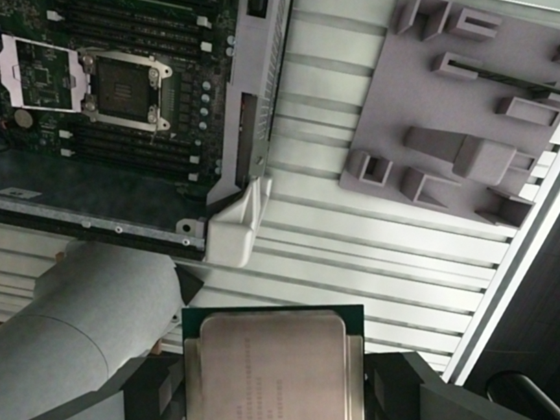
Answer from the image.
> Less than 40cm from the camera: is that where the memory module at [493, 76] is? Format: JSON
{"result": true}
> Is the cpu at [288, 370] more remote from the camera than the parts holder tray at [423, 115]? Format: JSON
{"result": false}
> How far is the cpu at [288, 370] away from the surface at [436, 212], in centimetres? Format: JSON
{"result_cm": 34.8}
